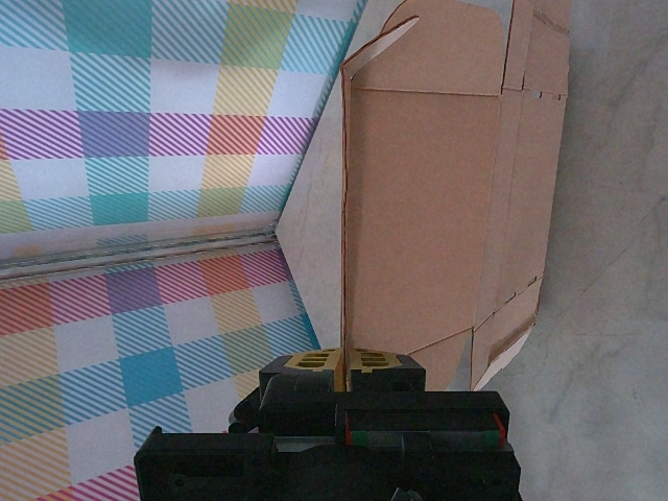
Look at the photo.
If I'm looking through this camera, how far away is the unfolded pinkish-brown cardboard box seen at x=414, y=264? Use cm. Just the number.
=> 22.0
Does the camera see pixel x=38, y=26 from a shorter distance than pixel x=84, y=351?
=> Yes
How far from the camera would you say pixel x=641, y=483 is? Use cm. Just the number.
=> 33.8
From the camera, how far is pixel x=392, y=333? Use cm. Just the number.
=> 22.5
Where along the depth axis is pixel x=610, y=428, counting from the camera? Use cm. Just the number.
=> 35.4
Depth estimate for pixel x=33, y=277, please. Use cm. Just the number.
=> 78.4
what depth is pixel x=389, y=453 at
Use cm. Just the number.
=> 11.0
